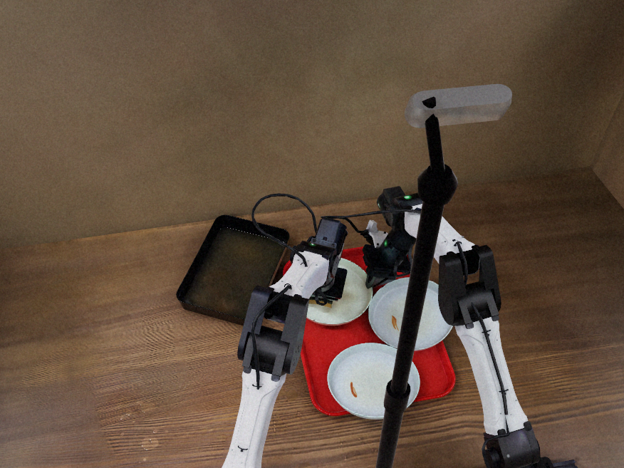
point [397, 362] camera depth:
0.86 meters.
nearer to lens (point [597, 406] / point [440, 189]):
Point [440, 189].
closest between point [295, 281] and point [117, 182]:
Point [295, 281].
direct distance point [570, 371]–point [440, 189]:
1.02 meters.
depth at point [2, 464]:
1.35 meters.
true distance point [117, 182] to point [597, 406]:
1.12 meters.
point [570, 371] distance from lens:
1.50 meters.
